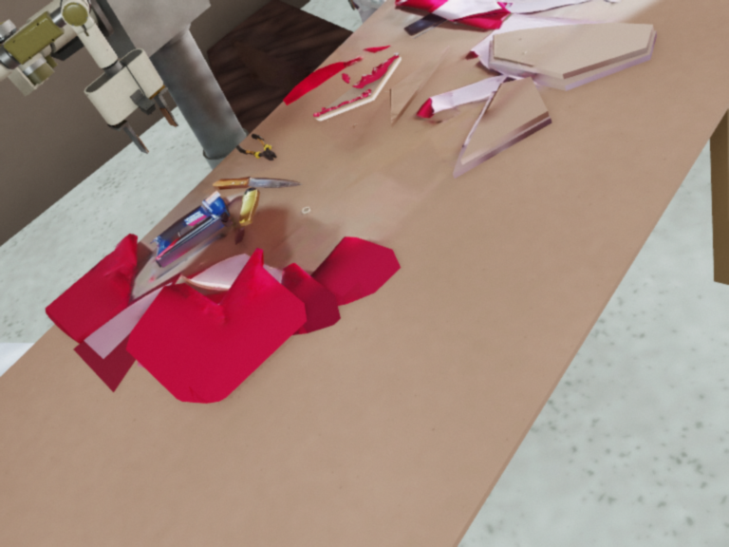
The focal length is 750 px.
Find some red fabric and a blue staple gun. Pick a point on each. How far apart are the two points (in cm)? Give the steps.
Red fabric: pixel (100, 285), depth ≈ 190.8 cm
Blue staple gun: pixel (199, 229), depth ≈ 191.9 cm
Offset across the image ≈ 28.8 cm
Depth offset = 191.9 - 190.8 = 1.1 cm
Straight-line distance = sqrt(offset across the image^2 + depth offset^2) = sqrt(28.8^2 + 1.1^2) = 28.8 cm
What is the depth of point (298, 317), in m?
1.567
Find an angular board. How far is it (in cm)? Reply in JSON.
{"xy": [345, 102], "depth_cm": 211.7}
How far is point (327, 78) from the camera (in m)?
2.295
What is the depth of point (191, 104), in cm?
217.3
